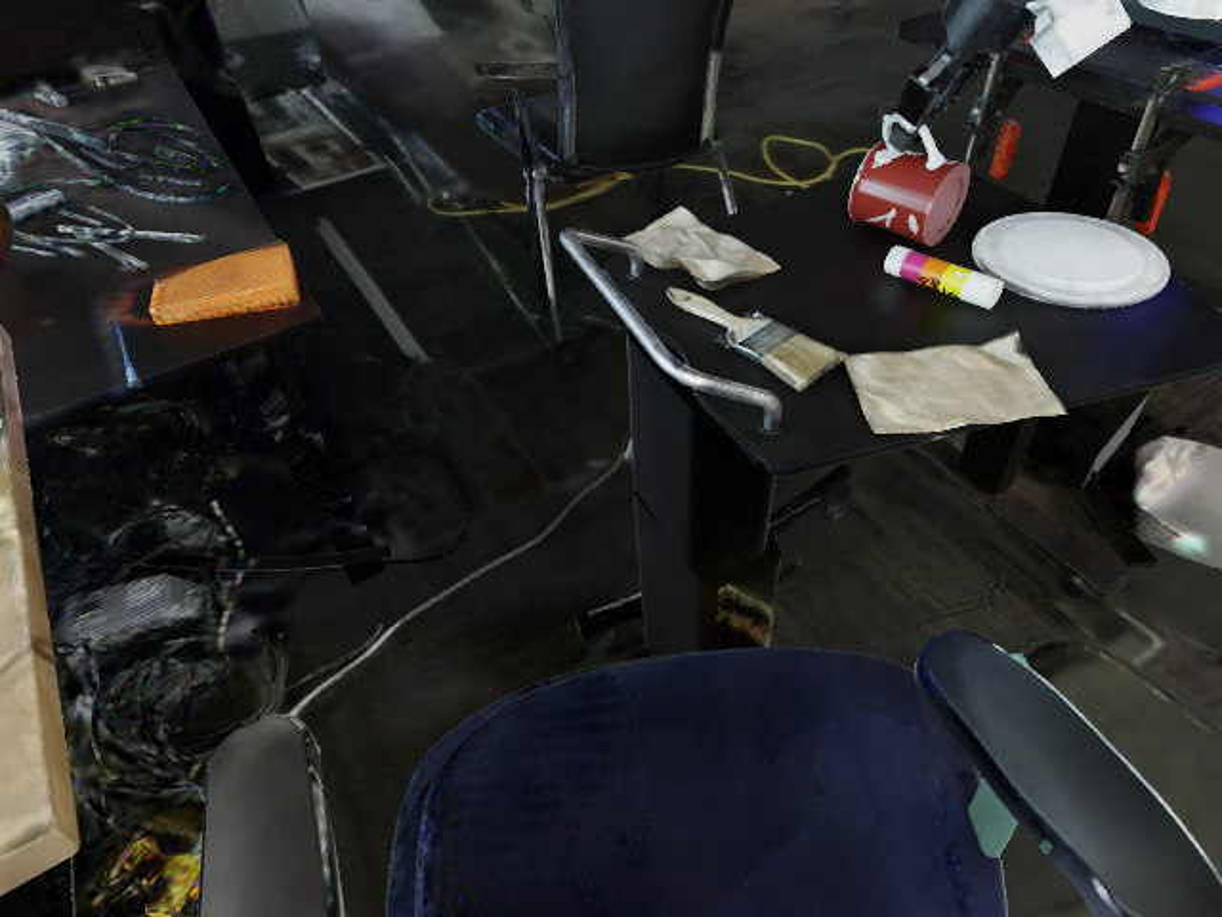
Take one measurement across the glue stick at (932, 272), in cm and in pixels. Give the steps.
Actual span ≈ 8.5 cm
Edges: (886, 257), (964, 283)
Apparent span = √((964 − 886)² + (283 − 257)²) = 82 px
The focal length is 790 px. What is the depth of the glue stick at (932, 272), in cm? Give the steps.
Depth = focal length × actual span ÷ apparent span = 790 × 8.5 ÷ 82 = 81.9 cm
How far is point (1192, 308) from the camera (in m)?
0.78
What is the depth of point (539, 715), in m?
0.72
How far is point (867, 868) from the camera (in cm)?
61.7
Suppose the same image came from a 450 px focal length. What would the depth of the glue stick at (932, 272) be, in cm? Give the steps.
Depth = focal length × actual span ÷ apparent span = 450 × 8.5 ÷ 82 = 46.6 cm
